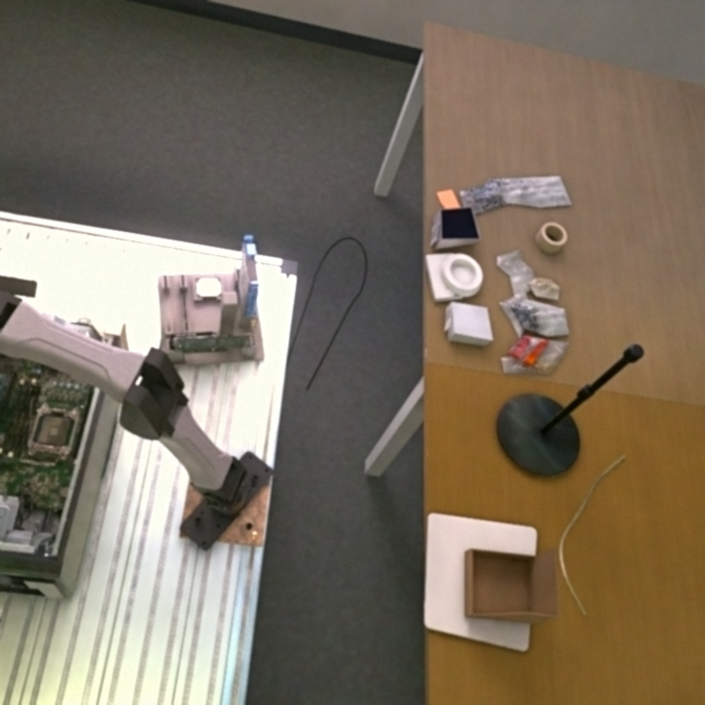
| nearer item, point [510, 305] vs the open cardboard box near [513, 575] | The open cardboard box near [513, 575]. |
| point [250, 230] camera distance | 2.69 meters. |
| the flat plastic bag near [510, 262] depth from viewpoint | 1.88 meters. |
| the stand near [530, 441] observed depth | 1.64 meters. |
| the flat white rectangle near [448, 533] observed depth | 1.52 meters. |
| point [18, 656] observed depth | 1.21 meters. |
